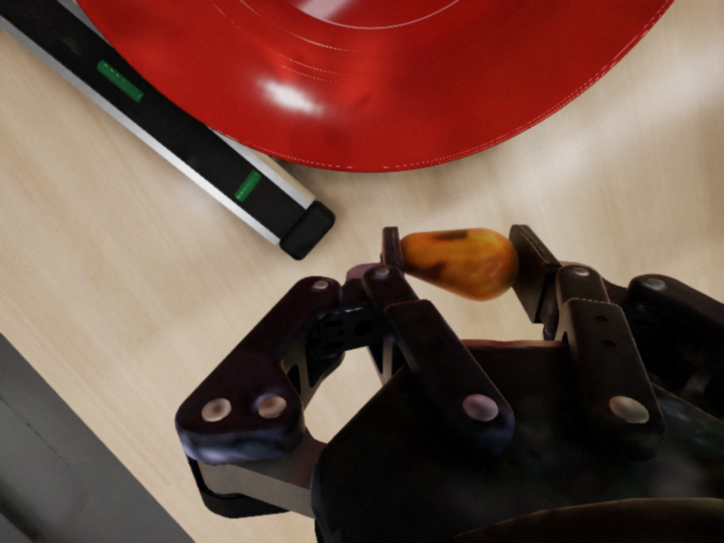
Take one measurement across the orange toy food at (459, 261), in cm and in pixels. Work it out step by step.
Real size ≈ 2.6 cm
Edge pixels: (458, 229), (461, 297)
Size in the image = √((461 - 458)² + (297 - 229)²) = 68 px
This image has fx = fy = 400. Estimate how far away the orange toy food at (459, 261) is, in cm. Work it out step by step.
Depth = focal length × real size / size in the image = 400 × 2.6 / 68 = 15.3 cm
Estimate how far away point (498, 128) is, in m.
0.168
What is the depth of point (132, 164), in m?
0.211
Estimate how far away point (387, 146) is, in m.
0.175
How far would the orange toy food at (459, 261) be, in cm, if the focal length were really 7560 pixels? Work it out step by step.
Depth = focal length × real size / size in the image = 7560 × 2.6 / 68 = 289.1 cm
